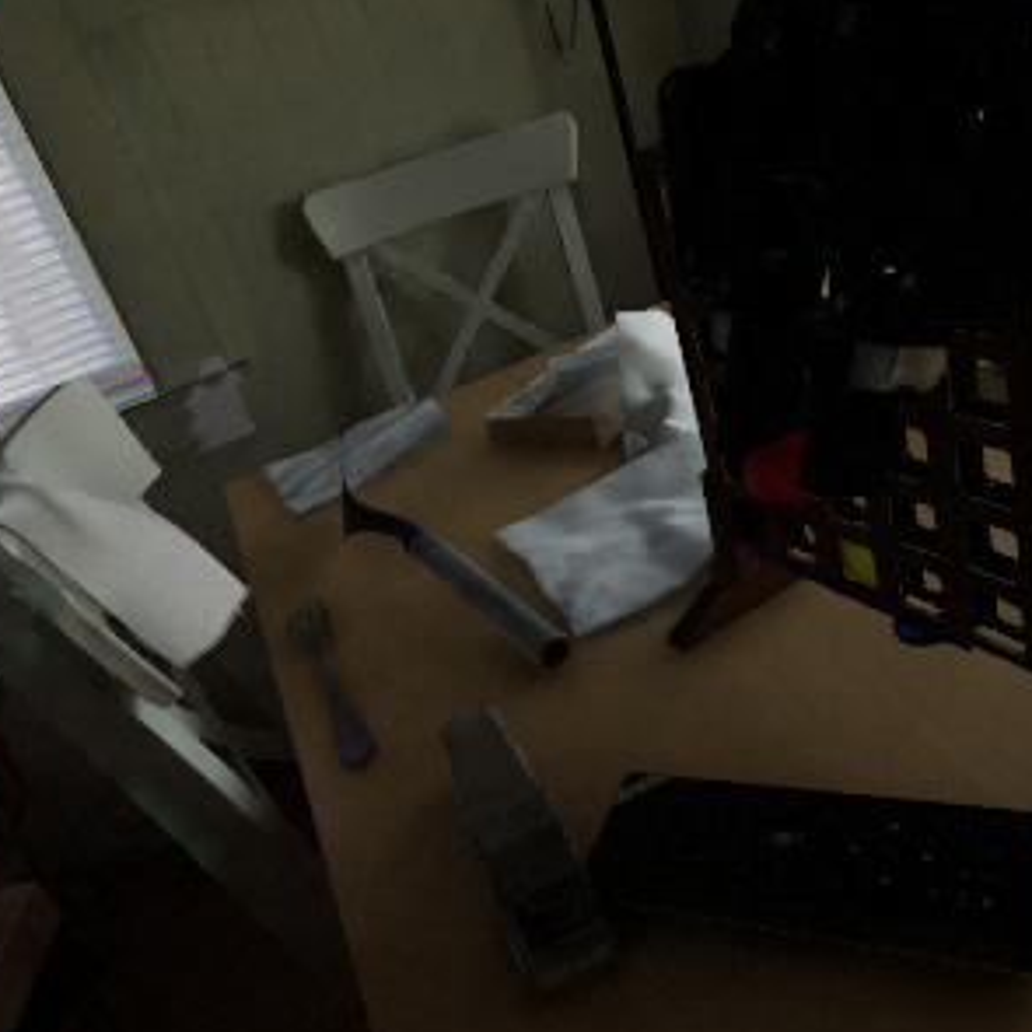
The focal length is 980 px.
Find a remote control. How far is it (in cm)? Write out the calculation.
Location: (869, 862)
Endpoints: (818, 937), (836, 791)
Span in pixels = sqrt((836 - 818)^2 + (937 - 791)^2) = 147 px
Real span: about 5.5 cm
Depth = focal length * real span / span in pixels = 980 * 5.5 / 147 = 36.7 cm
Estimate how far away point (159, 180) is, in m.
1.45
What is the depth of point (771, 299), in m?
0.25
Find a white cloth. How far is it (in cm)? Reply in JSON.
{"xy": [96, 540], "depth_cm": 53.4}
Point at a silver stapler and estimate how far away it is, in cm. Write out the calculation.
Location: (519, 869)
Endpoints: (483, 865), (562, 829)
Span in pixels = sqrt((562 - 483)^2 + (865 - 829)^2) = 87 px
Real span: about 3.1 cm
Depth = focal length * real span / span in pixels = 980 * 3.1 / 87 = 34.9 cm
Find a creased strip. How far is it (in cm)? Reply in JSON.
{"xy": [295, 477], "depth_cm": 91.3}
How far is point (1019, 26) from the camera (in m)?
0.17
